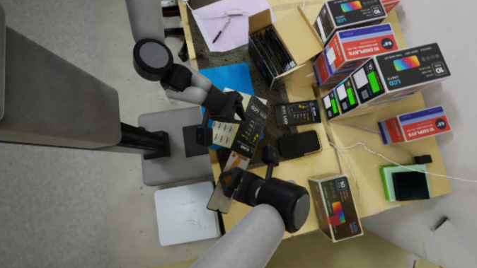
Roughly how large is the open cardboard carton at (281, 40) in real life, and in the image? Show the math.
True size ≈ 22.9 cm
Edges: (251, 58), (311, 23)
Size in pixels = √((311 - 251)² + (58 - 23)²) = 69 px
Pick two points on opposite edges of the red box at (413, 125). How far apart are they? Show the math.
True size ≈ 9.1 cm
Edges: (410, 112), (417, 139)
Size in pixels = √((417 - 410)² + (139 - 112)²) = 28 px
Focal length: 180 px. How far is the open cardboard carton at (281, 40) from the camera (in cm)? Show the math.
Distance = focal length × true size / size in pixels = 180 × 22.9 / 69 = 59.7 cm
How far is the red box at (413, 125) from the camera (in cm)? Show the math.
Distance = focal length × true size / size in pixels = 180 × 9.1 / 28 = 58.5 cm
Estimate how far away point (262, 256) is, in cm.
19.7
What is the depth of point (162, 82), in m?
0.371
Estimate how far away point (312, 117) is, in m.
0.680
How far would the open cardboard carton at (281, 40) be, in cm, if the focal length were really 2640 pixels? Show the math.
Distance = focal length × true size / size in pixels = 2640 × 22.9 / 69 = 876.2 cm
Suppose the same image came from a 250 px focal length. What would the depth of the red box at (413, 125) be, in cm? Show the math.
Distance = focal length × true size / size in pixels = 250 × 9.1 / 28 = 81.2 cm
